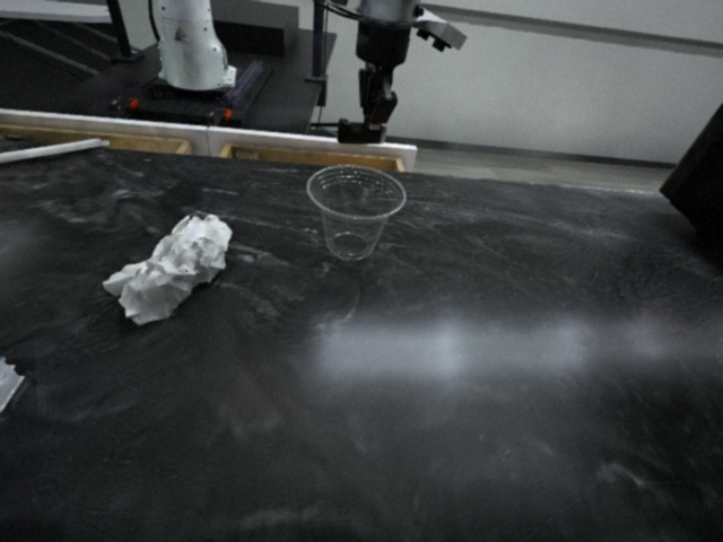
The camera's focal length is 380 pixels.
the white crumpled tissue @ <196, 241> vs the white wrapped stick @ <32, 155> nearer camera	white crumpled tissue
depth order point <243, 488> vs point <380, 373> - farther	point <380, 373>
camera depth of the clear plastic cup @ <342, 210> (millimetres)	437
depth at point <411, 437> (millimetres)	280
measured distance the white wrapped stick @ <32, 155> to the white crumpled tissue @ <196, 241> (millimetres)	328
